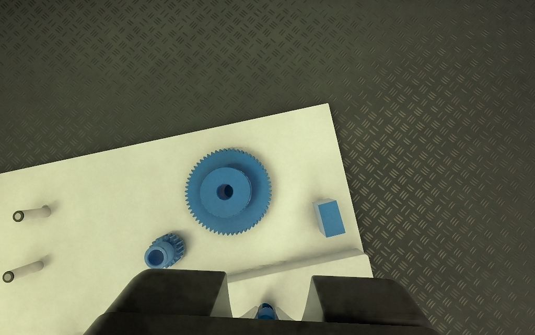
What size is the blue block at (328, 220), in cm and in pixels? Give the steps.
Actual size ≈ 2.4 cm
Opposite edges: (323, 199), (333, 236)
Size in pixels = sqrt((333 - 323)^2 + (236 - 199)^2) = 38 px
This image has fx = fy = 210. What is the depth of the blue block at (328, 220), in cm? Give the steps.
Depth = focal length * actual size / size in pixels = 210 * 2.4 / 38 = 13.3 cm
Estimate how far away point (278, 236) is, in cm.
16.0
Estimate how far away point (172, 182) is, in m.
0.164
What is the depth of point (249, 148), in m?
0.165
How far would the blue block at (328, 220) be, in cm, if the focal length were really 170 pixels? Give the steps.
Depth = focal length * actual size / size in pixels = 170 * 2.4 / 38 = 10.7 cm
